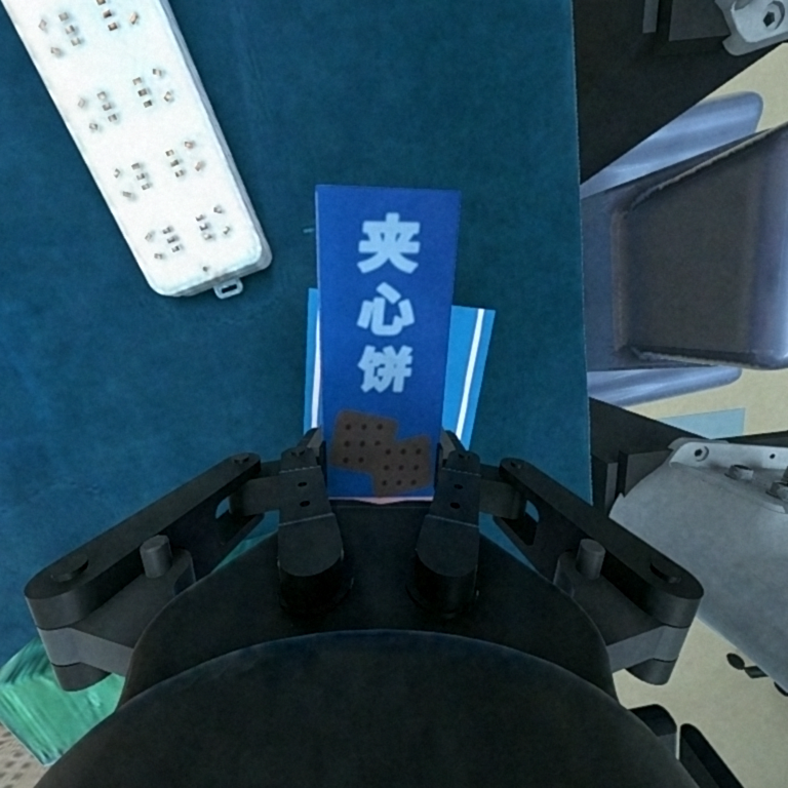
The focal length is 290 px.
Am I, at my fingertips, closer than 500 millimeters to the white power strip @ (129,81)?
Answer: Yes
